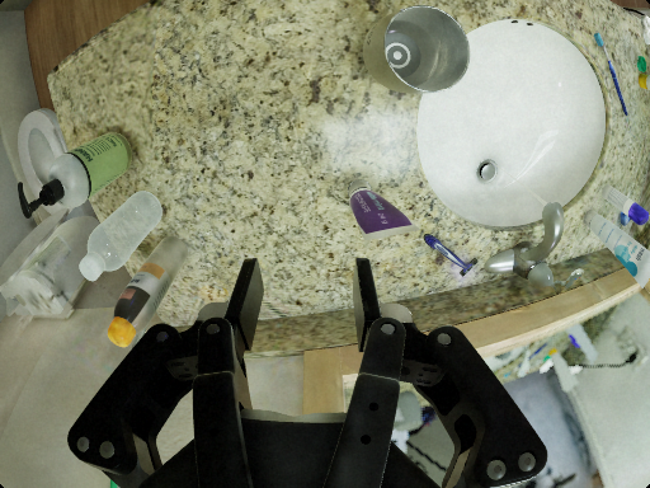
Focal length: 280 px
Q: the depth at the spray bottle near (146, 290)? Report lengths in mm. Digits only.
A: 298
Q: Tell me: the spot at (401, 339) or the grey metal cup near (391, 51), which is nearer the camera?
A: spot at (401, 339)
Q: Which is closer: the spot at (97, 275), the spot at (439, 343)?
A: spot at (439, 343)
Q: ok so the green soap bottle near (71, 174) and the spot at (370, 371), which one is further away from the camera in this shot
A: green soap bottle near (71, 174)
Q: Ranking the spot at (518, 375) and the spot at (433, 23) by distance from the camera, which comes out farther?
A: spot at (518, 375)
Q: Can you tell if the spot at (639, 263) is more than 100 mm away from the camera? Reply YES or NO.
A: YES.
